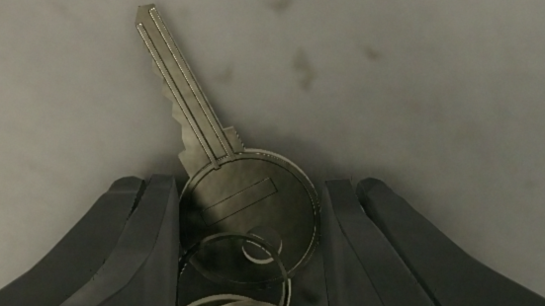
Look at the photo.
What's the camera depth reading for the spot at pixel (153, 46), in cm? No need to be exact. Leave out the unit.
15
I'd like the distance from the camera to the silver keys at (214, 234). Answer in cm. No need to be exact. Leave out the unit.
15
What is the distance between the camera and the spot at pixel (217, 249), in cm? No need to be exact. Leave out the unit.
15
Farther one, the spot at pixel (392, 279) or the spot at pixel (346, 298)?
spot at pixel (346, 298)
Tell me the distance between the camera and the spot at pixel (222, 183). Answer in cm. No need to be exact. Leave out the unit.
15
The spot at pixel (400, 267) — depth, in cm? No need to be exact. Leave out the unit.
11
